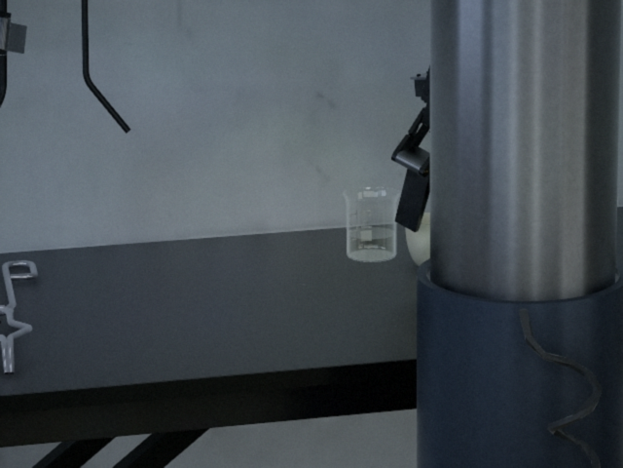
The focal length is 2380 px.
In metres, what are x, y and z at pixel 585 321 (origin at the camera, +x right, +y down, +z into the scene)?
(0.196, 0.062, 1.697)

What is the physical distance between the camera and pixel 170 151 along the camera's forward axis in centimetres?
225.2

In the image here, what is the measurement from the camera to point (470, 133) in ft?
5.495

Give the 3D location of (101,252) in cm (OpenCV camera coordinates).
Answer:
(-19.6, 1.7, 222.1)

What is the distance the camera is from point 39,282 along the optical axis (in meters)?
2.128

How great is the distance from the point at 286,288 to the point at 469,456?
414 millimetres

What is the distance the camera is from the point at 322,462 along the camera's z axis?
2.374 metres

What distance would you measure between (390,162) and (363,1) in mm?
161

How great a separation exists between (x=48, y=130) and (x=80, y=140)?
32 millimetres

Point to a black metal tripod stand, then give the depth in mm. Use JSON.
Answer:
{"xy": [100, 97], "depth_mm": 2083}

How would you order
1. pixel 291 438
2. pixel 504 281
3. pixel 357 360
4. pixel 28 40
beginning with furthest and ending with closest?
pixel 291 438 > pixel 28 40 > pixel 357 360 > pixel 504 281

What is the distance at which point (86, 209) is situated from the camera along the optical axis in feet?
7.367

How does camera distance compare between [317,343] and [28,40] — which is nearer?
[317,343]

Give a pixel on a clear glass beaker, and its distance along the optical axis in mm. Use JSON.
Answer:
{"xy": [363, 213], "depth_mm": 2160}

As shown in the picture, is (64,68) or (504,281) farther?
(64,68)

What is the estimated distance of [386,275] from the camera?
213.4cm

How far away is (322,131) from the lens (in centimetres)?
228.5

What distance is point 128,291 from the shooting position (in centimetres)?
209.8

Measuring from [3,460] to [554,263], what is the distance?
31.00 inches
